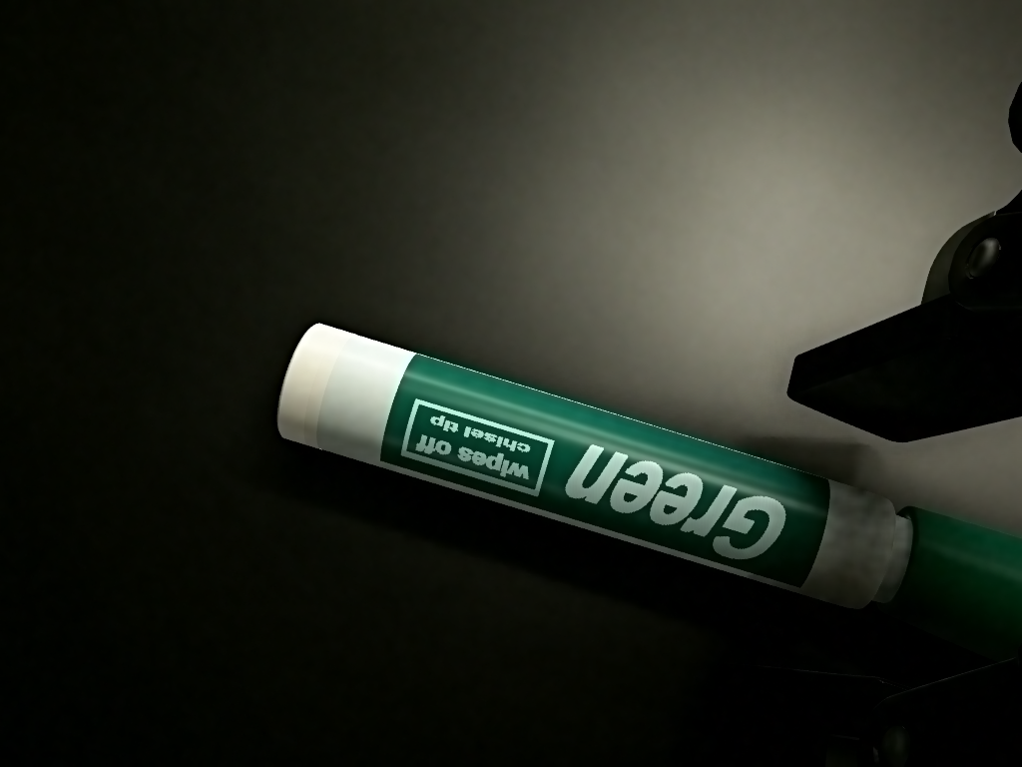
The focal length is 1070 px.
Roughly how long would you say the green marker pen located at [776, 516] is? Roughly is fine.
4 inches
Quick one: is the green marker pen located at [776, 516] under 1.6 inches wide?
yes
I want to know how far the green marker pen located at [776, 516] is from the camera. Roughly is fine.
6 inches
